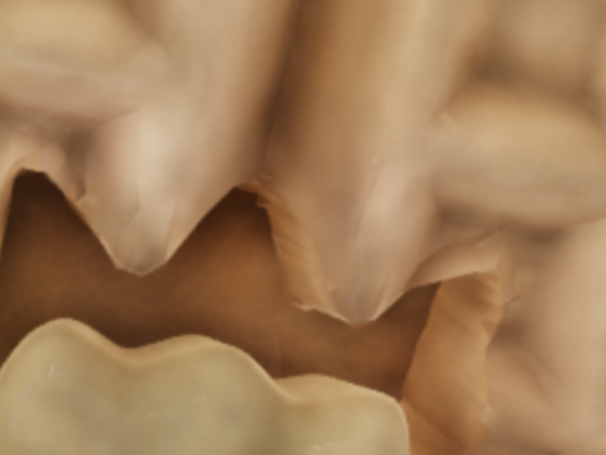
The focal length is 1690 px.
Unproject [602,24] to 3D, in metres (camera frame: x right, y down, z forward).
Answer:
(0.011, -0.008, 0.066)

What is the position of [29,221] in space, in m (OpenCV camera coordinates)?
(-0.011, 0.000, 0.067)

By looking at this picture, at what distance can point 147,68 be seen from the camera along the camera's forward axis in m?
0.06

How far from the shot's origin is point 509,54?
0.215 ft

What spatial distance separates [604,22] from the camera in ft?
0.22

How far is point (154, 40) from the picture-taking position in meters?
0.06

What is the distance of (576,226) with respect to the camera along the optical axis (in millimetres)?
66

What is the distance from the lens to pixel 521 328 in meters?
0.07

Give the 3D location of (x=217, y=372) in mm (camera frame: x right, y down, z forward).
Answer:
(-3, 5, 62)

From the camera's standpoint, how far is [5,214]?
0.07m

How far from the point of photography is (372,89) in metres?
0.06

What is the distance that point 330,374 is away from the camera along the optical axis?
7.1 cm
